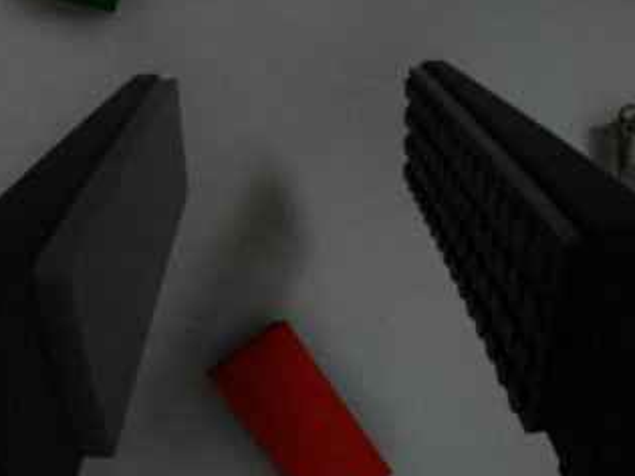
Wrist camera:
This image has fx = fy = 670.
Hey, which is nearer the camera, the red domino at (319, 448) or the silver cash box key at (621, 138)?
The red domino

Checking: how far is the surface at (567, 59) from my camera right now? (Unit: centimetres)
19.9 centimeters

Which has the larger depth value, the surface at (208, 273) or the surface at (398, 61)?
The surface at (398, 61)

Is the surface at (533, 164) nearer the camera than the surface at (103, 83), or is it the reverse?
The surface at (533, 164)

Distance of the surface at (434, 313) from the lens? (Unit: centimetres)
16.1 centimeters

